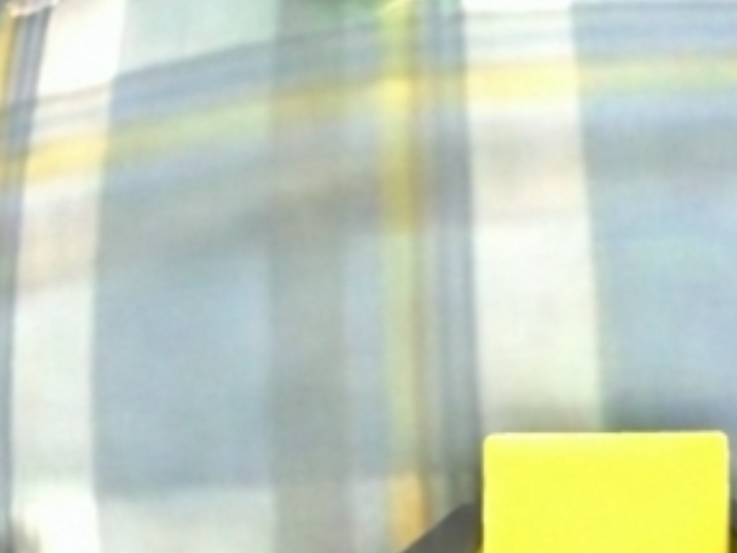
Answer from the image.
* **the surface at (641, 154) ↔ the yellow cube at (651, 549) distance:** 7.0 cm
* **camera-to-yellow cube at (651, 549) distance:** 8.2 cm
* **more remote of the surface at (62, 47) and the surface at (566, 190):** The surface at (62, 47)
* **dist the surface at (211, 65) to the surface at (479, 185):** 5.9 cm
* **camera depth of the surface at (641, 154):** 12.6 cm
* **range to the surface at (259, 357):** 13.0 cm
* **the surface at (479, 185) observed depth:** 13.0 cm
